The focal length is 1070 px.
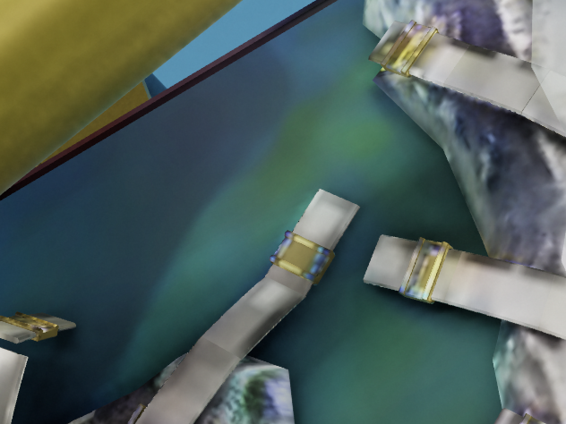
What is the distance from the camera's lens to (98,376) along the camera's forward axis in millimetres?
385

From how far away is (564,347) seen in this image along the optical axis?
30.8 cm

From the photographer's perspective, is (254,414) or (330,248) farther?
(330,248)

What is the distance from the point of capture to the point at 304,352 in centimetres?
35.7

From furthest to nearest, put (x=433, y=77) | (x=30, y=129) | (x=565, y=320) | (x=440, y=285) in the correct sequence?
(x=433, y=77) > (x=440, y=285) > (x=565, y=320) > (x=30, y=129)

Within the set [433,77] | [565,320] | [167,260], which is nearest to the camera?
[565,320]

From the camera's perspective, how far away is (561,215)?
325mm

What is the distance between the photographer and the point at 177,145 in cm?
41.4

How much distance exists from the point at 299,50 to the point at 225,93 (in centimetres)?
3.3

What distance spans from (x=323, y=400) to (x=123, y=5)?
0.191m

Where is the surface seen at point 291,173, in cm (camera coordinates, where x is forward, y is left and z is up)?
(38.9, -0.3, 1.4)

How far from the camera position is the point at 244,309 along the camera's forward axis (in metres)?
0.361

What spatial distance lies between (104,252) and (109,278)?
1.2 cm

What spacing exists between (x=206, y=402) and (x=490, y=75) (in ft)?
0.454

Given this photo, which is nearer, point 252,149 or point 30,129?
point 30,129

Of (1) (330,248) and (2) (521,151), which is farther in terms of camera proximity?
(1) (330,248)

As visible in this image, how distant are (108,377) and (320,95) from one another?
12.8cm

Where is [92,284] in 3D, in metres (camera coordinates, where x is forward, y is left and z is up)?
(0.403, 0.071, -0.027)

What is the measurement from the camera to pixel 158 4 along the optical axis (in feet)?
0.629

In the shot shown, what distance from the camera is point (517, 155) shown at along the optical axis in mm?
338

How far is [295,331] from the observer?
362 mm

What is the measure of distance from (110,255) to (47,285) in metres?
0.028

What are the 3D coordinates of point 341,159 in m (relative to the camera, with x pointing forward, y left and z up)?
(0.382, -0.021, 0.019)
